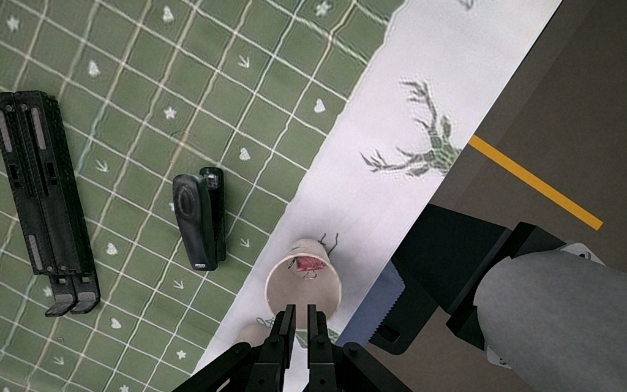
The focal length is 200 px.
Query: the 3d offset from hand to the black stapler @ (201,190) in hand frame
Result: Left by 10.4cm, up by 10.2cm and forward by 5.0cm
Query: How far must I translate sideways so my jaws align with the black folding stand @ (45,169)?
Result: Left by 30.5cm
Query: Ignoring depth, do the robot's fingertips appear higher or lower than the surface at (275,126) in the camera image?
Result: Lower
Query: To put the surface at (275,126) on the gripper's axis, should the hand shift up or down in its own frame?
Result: Up
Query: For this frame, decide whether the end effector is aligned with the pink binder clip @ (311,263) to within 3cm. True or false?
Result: True
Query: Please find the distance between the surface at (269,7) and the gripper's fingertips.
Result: 31.9cm
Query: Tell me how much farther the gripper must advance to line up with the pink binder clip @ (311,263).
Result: 9.1cm
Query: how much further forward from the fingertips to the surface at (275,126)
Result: 9.2cm
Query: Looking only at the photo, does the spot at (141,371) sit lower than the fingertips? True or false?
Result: True
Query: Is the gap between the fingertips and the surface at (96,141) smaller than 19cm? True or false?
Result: False
